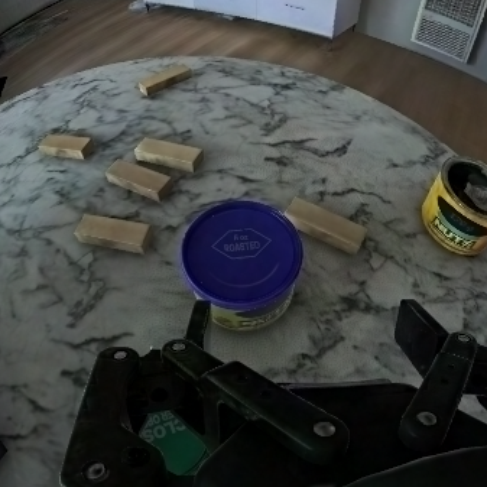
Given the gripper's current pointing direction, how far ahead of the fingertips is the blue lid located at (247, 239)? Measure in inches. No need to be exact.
4 in
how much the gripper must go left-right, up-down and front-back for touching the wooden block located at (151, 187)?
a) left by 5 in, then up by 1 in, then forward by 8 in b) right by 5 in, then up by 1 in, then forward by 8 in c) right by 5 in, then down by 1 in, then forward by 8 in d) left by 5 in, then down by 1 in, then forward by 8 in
a) left by 5 in, then up by 1 in, then forward by 8 in
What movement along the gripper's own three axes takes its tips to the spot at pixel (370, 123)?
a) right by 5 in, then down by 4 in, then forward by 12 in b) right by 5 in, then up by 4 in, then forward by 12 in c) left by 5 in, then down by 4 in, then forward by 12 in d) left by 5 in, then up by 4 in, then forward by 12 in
b) right by 5 in, then up by 4 in, then forward by 12 in
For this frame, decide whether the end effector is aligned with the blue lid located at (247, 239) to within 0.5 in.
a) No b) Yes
a) No
